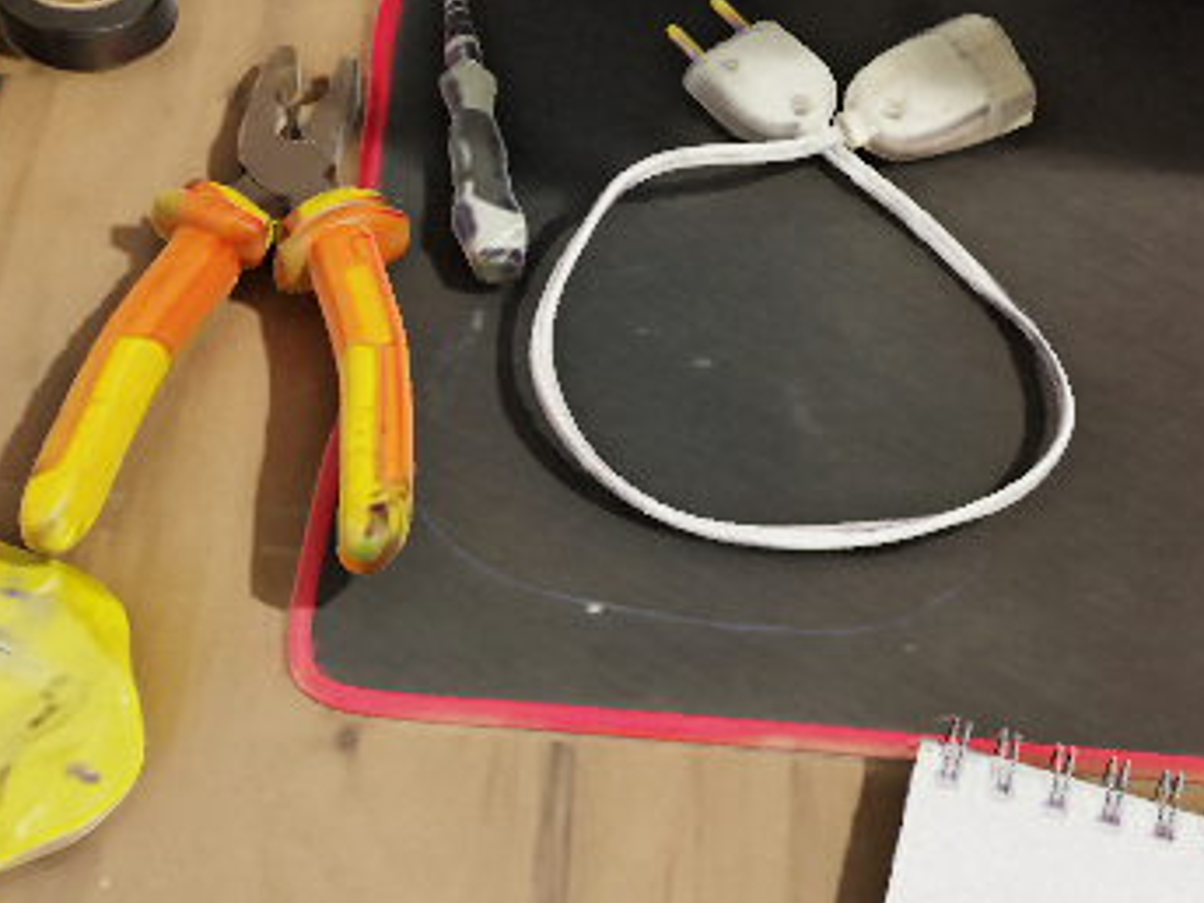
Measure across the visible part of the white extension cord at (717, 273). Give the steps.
Actual size ~ 13.3 cm
Endpoints: (553, 273), (989, 273)
Size in pixels = 989 - 553 = 436 px
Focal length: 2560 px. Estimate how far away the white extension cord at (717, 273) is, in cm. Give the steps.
Depth = focal length * actual size / size in pixels = 2560 * 13.3 / 436 = 78.1 cm
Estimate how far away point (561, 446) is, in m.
0.702
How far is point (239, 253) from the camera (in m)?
0.731
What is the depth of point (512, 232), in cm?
73.9
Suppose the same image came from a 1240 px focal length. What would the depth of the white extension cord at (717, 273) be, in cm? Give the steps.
Depth = focal length * actual size / size in pixels = 1240 * 13.3 / 436 = 37.8 cm
